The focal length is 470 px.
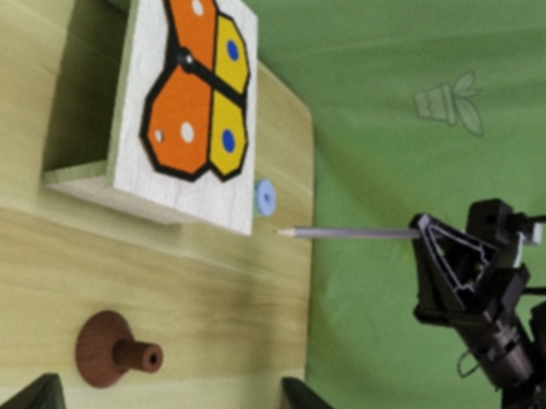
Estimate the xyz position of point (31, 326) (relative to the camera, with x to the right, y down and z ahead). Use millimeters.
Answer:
(-188, 100, 332)

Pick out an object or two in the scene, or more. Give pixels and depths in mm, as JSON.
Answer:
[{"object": "small wooden stand", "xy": [229, 200], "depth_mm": 424}, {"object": "butterfly", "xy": [191, 71], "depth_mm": 378}]

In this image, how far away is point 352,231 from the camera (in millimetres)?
340

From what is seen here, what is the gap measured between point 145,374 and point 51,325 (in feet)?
0.436

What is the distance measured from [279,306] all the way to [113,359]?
37.8cm

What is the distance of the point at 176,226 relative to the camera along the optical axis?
0.511 meters

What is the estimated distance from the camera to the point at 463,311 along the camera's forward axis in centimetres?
36.3

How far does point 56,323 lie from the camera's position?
35.5 centimetres

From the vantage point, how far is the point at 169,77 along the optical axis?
35.2cm

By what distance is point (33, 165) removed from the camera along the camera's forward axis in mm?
346

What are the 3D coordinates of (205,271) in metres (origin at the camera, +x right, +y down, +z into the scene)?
(-0.079, 0.080, 0.555)

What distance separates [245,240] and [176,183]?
30.0cm

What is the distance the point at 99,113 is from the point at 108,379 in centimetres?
24.7

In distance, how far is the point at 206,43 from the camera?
0.405 meters

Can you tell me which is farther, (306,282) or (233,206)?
(306,282)

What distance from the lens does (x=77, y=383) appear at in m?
0.368

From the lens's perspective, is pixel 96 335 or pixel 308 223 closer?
pixel 96 335

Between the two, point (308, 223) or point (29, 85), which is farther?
point (308, 223)
